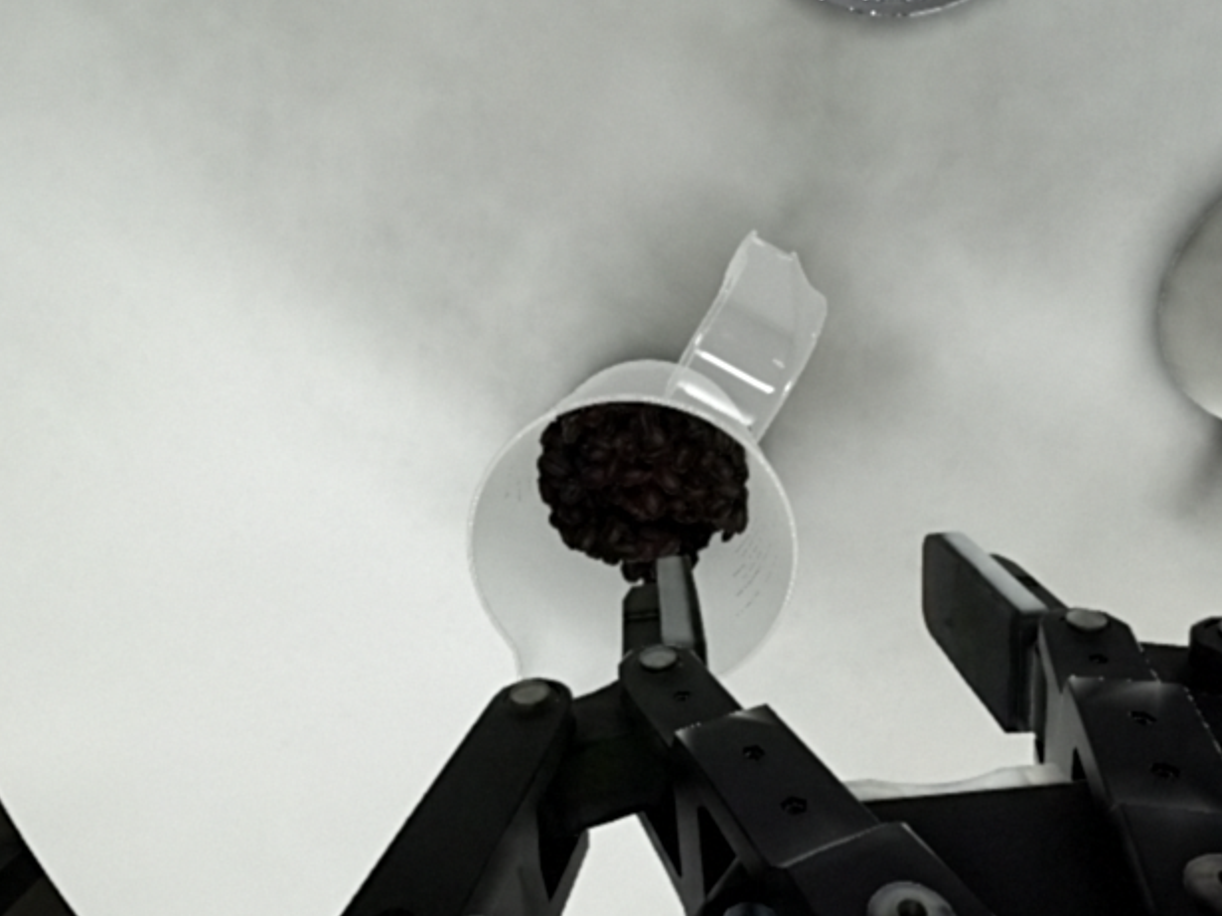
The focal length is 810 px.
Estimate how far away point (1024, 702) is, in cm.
13.0
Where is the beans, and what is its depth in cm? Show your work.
Position in the image: (601, 529)
Opposite edges: (562, 539), (627, 519)
Span in the image = √((627 − 562)² + (539 − 519)²) = 68 px
Actual span ≈ 2.1 cm
Depth = focal length × actual span ÷ span in the image = 810 × 2.1 ÷ 68 = 25.0 cm
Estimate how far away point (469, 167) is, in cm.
26.2
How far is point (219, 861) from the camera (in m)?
0.35
